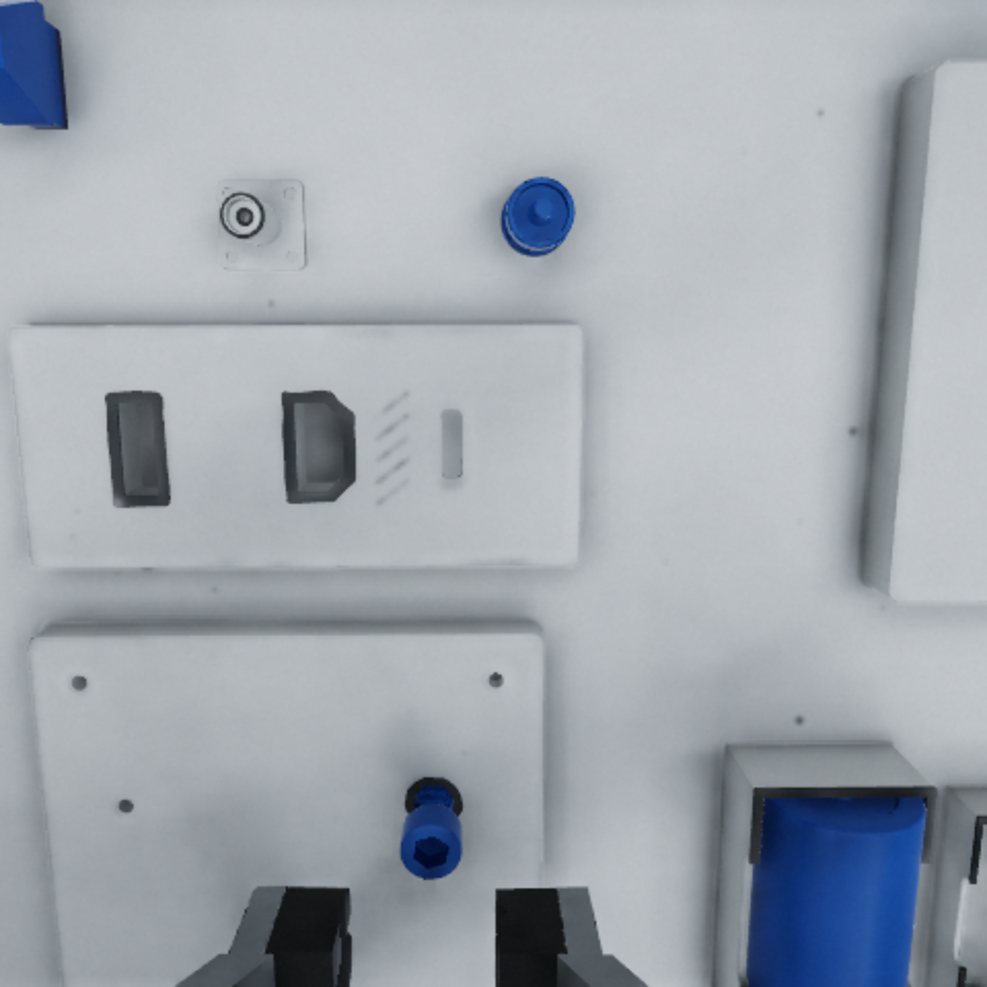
For the large blue battery cylinder versus the small blue block, the deeper object is the large blue battery cylinder.
The length of the small blue peg @ (x=439, y=839) is about two centimetres.
The vector from the small blue block @ (x=5, y=62) to the large blue battery cylinder @ (x=817, y=916) has a length of twenty-two centimetres.
